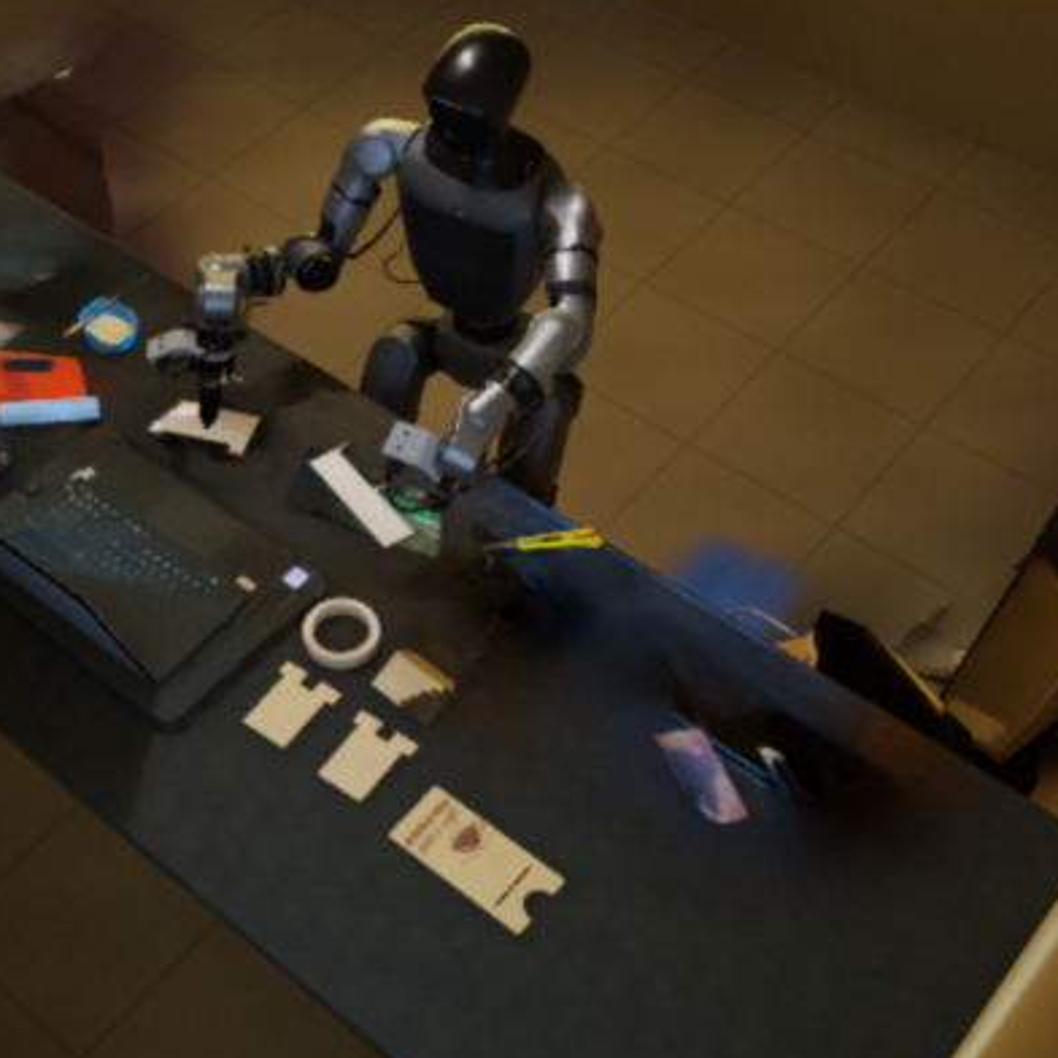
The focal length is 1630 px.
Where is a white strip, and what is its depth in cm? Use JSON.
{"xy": [371, 511], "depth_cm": 220.9}
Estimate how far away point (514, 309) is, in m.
2.267
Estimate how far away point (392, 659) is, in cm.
205.9
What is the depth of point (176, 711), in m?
2.013
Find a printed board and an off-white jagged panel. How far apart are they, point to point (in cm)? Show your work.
Printed board: at (489, 862), depth ≈ 187.7 cm
Off-white jagged panel: at (190, 425), depth ≈ 232.6 cm
Offset across the image ≈ 65.1 cm
Depth offset = 232.6 - 187.7 = 44.9 cm
Total distance = sqrt(offset across the image^2 + depth offset^2) = sqrt(65.1^2 + 44.9^2) = 79.1 cm
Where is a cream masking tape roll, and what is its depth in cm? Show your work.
Position in the image: (322, 608)
Opposite edges: (302, 634), (379, 634)
Apparent span = 379 - 302 = 77 px
Real span ≈ 9.8 cm
Distance from the camera = focal length * real span / apparent span = 1630 * 9.8 / 77 = 207.5 cm
